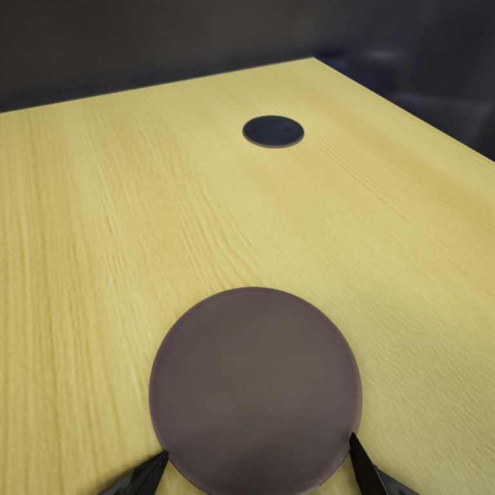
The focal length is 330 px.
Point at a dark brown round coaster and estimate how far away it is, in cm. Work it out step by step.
Pixel: (265, 367)
Opposite edges: (149, 390), (362, 390)
Apparent size = 362 − 149 = 213 px
Actual size ≈ 9.9 cm
Depth = focal length × actual size ÷ apparent size = 330 × 9.9 ÷ 213 = 15.3 cm
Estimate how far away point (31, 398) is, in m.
0.15
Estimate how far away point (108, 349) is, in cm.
16.8
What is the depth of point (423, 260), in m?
0.21
